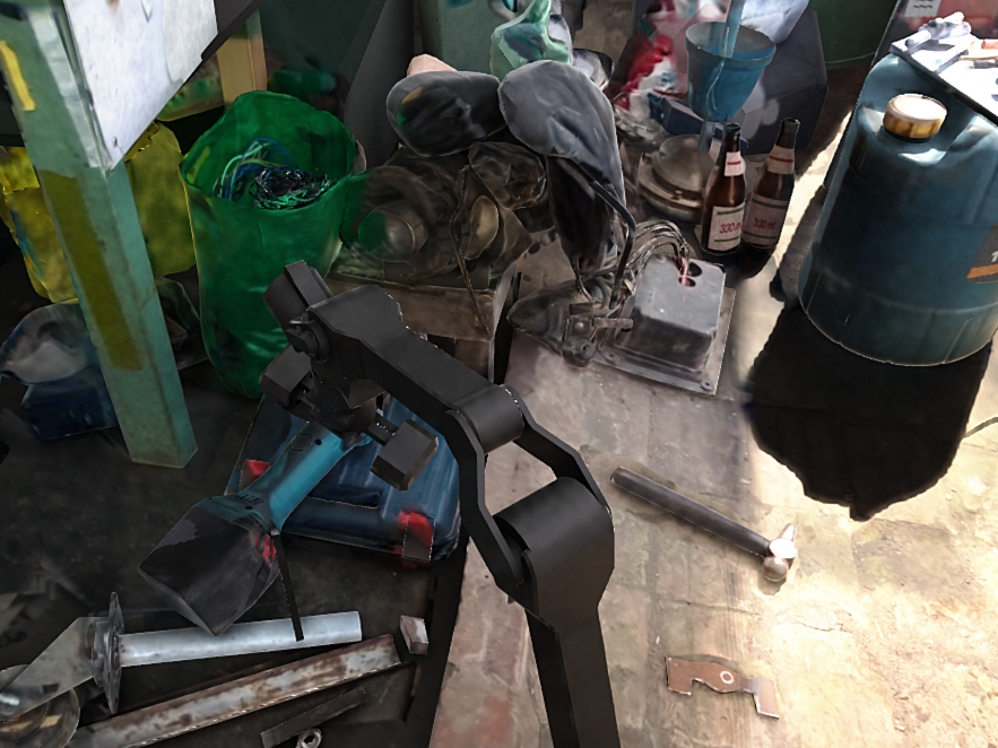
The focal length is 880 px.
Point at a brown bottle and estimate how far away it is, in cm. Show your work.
Position in the image: (728, 196)
Edge pixels: (718, 254), (733, 123)
Size in pixels = sqrt((733 - 718)**2 + (254 - 123)**2) = 132 px
Actual size ~ 20.9 cm
Distance = focal length * actual size / size in pixels = 880 * 20.9 / 132 = 139.3 cm
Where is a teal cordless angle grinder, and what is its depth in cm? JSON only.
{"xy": [226, 557], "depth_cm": 92.3}
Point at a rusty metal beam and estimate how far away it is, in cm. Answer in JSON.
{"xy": [337, 663], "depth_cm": 98.0}
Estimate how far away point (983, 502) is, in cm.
110.4
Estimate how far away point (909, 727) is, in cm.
89.9
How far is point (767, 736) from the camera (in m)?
0.89
